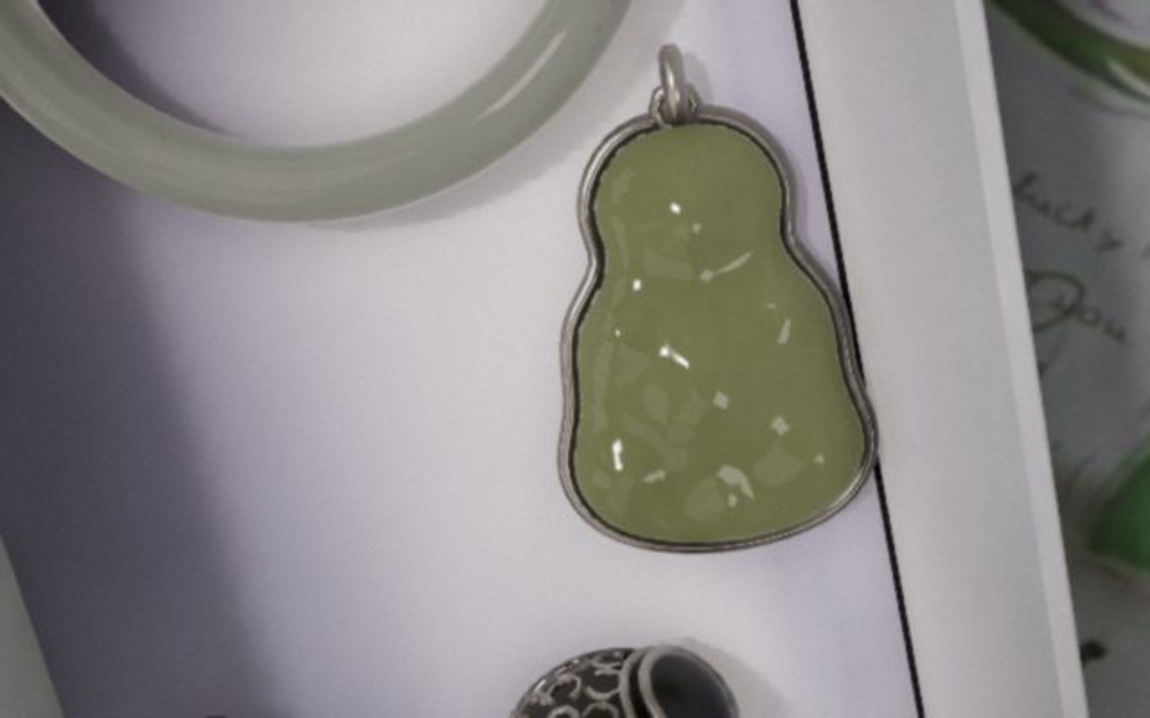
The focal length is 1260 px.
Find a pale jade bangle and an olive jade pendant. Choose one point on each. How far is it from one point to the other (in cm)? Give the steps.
Pale jade bangle: pixel (568, 52), depth ≈ 11.2 cm
Olive jade pendant: pixel (707, 289), depth ≈ 12.0 cm
Difference in the image plane ≈ 2.4 cm
Depth difference = 12.0 - 11.2 = 0.8 cm
Total distance = sqrt(difference in the image plane^2 + depth difference^2) = sqrt(2.4^2 + 0.8^2) = 2.5 cm
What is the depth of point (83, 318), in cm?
12.6
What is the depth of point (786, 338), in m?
0.12
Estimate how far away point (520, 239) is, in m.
0.13
